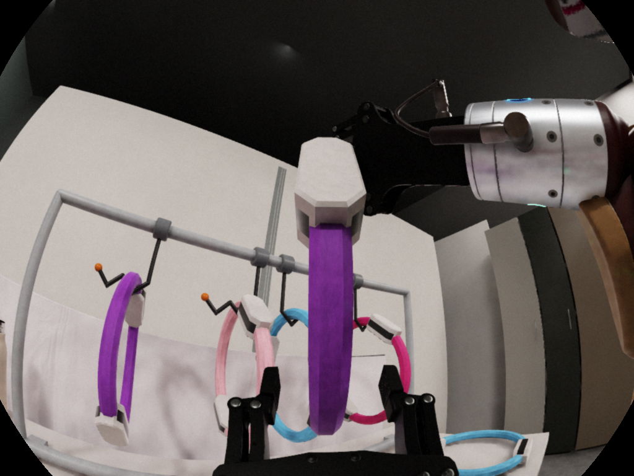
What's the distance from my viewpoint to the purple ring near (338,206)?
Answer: 11.7 cm.
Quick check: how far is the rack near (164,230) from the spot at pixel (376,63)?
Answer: 180.8 cm.
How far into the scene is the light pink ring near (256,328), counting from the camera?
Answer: 32.8 cm.
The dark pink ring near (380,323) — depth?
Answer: 52.3 cm.
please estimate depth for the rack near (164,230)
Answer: 37.6 cm.
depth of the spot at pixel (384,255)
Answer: 148.9 cm.
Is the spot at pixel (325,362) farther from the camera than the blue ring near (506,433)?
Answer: No.
